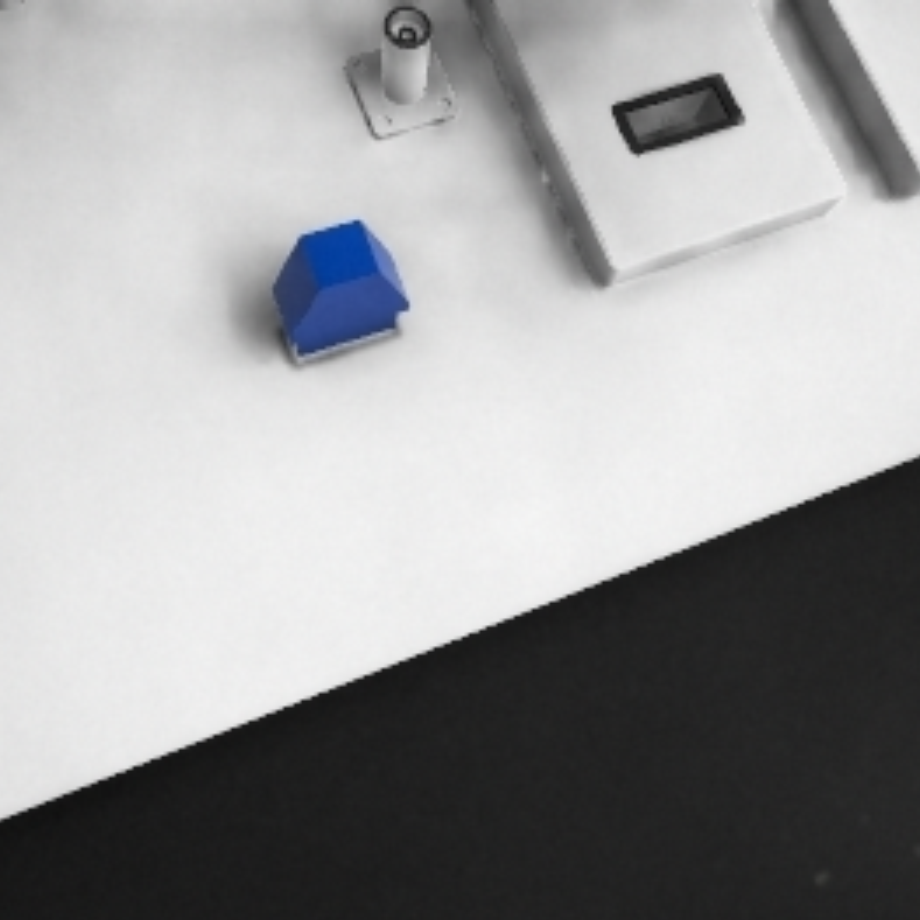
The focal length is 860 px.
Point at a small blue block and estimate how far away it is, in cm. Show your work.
Position in the image: (334, 295)
Edge pixels: (276, 305), (394, 266)
Size in the image = sqrt((394 - 276)^2 + (305 - 266)^2) = 124 px
Physical size: about 2.0 cm
Depth = focal length * physical size / size in the image = 860 * 2.0 / 124 = 13.9 cm
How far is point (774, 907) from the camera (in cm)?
14.6
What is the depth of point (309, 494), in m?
0.146
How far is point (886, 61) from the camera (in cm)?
16.7
